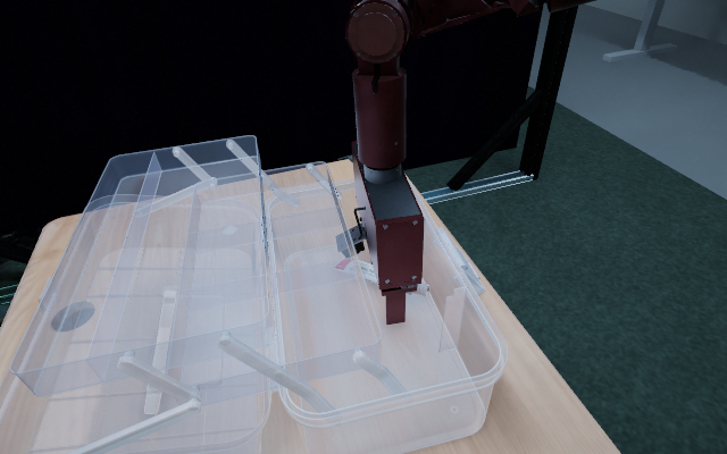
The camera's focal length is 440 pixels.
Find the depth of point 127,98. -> Looks like 145 cm.
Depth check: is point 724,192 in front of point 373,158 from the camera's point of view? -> No
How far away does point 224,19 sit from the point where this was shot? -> Point 224,19 sits about 144 cm away.
